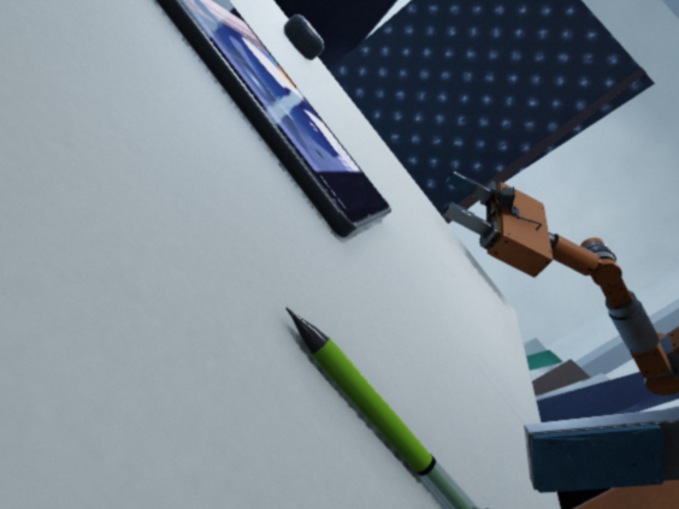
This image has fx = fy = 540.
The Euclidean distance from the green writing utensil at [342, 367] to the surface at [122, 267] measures 8.8 centimetres.
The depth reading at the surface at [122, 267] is 14.1 centimetres.
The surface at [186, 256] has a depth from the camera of 17.1 centimetres.
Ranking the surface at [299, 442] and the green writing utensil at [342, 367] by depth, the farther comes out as the green writing utensil at [342, 367].
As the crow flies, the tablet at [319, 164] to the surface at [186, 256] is 19.8 centimetres.
